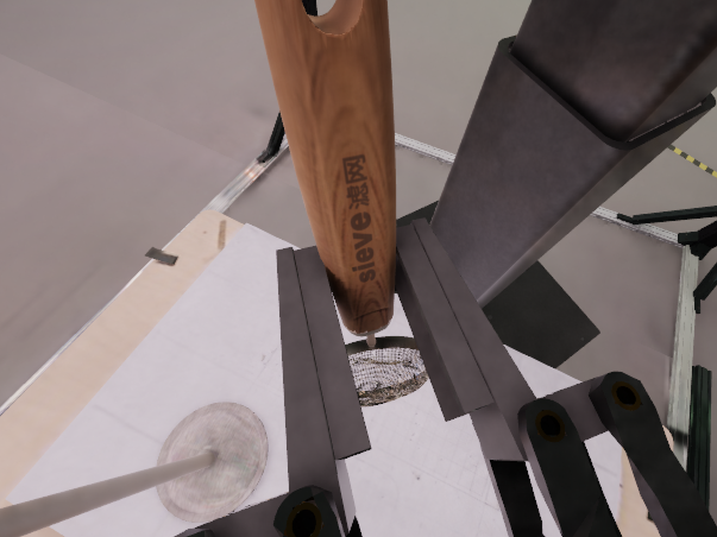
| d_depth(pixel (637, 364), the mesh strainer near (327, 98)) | 1024 millimeters |
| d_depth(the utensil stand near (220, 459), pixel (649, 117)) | 237 millimeters |
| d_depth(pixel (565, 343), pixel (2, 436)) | 220 millimeters |
